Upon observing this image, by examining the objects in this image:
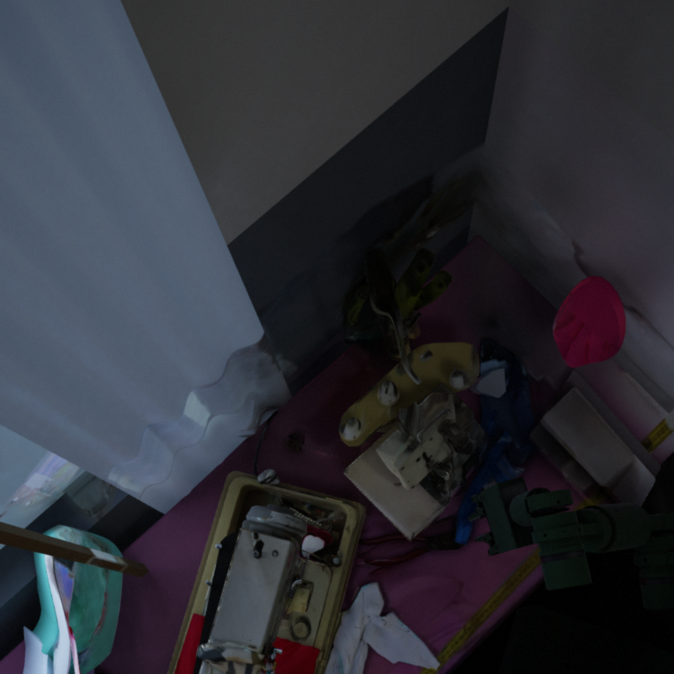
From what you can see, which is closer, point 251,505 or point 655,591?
point 655,591

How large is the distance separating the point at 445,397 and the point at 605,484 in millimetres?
318

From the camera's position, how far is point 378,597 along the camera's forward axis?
1579 mm

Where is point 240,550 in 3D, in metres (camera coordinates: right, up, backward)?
(-0.135, -0.300, -1.348)

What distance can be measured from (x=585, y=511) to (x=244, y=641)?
0.492m

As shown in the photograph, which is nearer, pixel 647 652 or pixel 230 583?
pixel 230 583

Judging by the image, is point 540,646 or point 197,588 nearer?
point 197,588

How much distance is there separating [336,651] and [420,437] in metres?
0.386

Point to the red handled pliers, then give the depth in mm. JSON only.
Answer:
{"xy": [447, 542], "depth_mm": 1604}

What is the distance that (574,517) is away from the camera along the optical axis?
118.4 cm

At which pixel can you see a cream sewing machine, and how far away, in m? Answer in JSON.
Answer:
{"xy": [263, 521], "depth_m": 1.371}

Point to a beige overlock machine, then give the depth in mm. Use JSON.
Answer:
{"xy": [413, 465], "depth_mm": 1471}

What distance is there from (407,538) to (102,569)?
0.484m

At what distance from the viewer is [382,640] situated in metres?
1.570

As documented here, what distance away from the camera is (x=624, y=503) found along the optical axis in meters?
1.330

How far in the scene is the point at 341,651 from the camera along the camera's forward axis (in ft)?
5.052

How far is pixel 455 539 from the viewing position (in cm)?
159.6

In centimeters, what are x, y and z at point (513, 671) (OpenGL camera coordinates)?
(35.8, -67.9, -195.1)

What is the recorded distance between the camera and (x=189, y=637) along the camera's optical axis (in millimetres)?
1509

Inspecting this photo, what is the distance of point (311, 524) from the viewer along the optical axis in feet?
5.204

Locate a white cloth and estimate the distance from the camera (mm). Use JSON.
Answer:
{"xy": [395, 640], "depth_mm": 1565}

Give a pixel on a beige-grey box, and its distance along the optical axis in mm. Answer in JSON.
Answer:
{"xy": [589, 456], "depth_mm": 1577}
